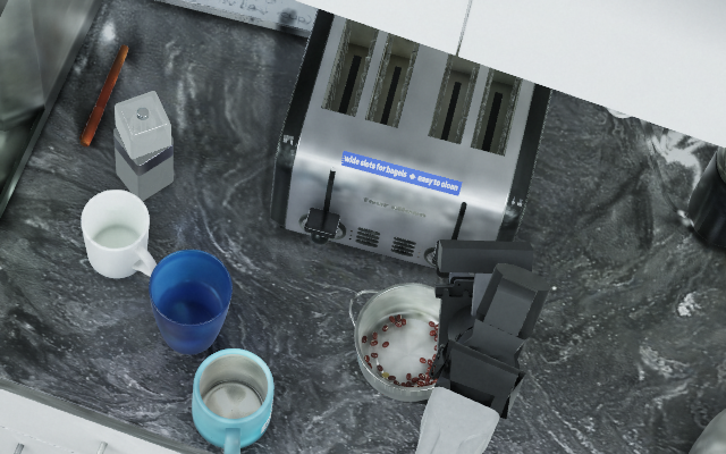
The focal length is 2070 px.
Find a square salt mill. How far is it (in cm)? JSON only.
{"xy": [148, 171], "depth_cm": 222.5}
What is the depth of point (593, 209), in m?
2.33
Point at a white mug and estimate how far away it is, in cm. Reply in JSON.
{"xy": [104, 217], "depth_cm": 223.8}
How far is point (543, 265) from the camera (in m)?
2.29
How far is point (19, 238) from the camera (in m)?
2.25
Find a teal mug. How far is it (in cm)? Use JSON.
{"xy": [237, 410], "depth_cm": 218.5}
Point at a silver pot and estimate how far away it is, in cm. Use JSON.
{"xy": [401, 345], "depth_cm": 220.0}
